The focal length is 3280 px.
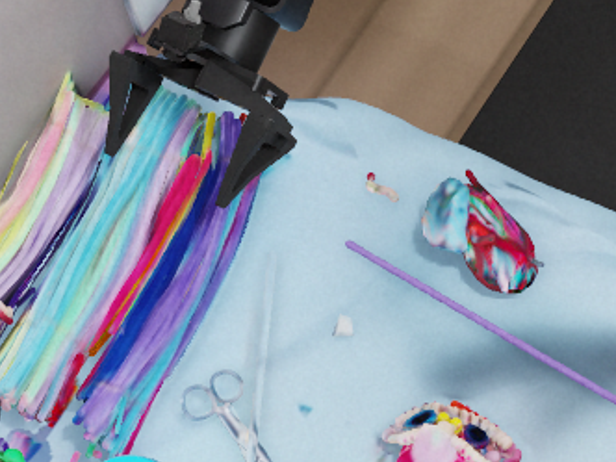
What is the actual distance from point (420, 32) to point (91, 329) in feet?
3.74

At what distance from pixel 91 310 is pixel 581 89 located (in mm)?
853

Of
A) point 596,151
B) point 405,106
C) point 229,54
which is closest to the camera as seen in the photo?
point 229,54

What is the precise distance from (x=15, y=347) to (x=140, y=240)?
13.4cm

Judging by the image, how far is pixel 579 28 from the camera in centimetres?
330.4

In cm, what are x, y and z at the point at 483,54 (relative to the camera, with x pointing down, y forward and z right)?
(-19.3, 359.3, 19.2)

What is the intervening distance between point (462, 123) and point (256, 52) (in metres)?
1.07

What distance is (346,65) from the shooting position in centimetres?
360.9

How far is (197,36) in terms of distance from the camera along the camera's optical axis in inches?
95.65

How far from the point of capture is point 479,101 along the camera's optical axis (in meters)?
3.56

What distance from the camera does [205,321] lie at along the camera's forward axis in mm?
2587

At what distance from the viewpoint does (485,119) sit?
3.26 meters

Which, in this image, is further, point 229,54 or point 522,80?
point 522,80

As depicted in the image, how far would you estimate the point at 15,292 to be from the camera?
2598mm

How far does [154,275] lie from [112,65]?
0.17 m

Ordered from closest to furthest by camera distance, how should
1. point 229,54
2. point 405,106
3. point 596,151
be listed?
1. point 229,54
2. point 596,151
3. point 405,106

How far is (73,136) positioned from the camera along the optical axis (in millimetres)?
2635

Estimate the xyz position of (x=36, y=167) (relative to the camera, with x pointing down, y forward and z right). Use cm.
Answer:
(-5.0, 260.9, -21.5)

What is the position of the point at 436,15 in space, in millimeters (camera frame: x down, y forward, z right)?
(-238, 3629, 143)

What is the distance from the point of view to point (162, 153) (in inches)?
103.74

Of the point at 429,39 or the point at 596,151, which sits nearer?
the point at 596,151

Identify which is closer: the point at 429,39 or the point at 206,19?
the point at 206,19

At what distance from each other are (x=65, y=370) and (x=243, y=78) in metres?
0.27
